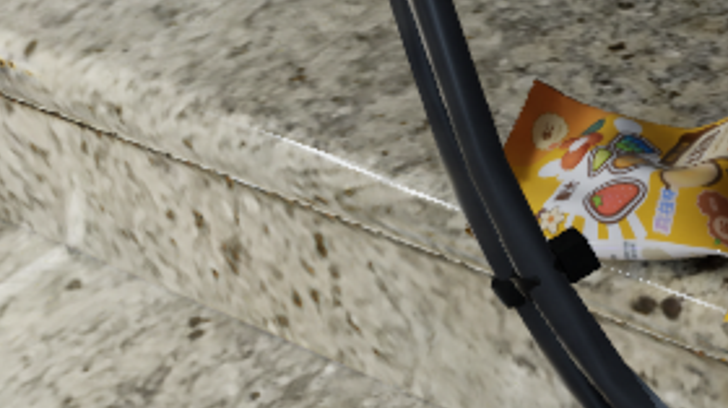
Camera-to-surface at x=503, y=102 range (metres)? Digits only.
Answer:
0.793
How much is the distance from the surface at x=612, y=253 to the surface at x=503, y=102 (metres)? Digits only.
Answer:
0.130
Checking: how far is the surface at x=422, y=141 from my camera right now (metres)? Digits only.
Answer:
0.773
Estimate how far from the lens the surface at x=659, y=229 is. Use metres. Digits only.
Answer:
0.673
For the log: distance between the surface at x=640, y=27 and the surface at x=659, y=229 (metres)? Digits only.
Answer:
0.184
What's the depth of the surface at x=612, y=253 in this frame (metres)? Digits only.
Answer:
0.680
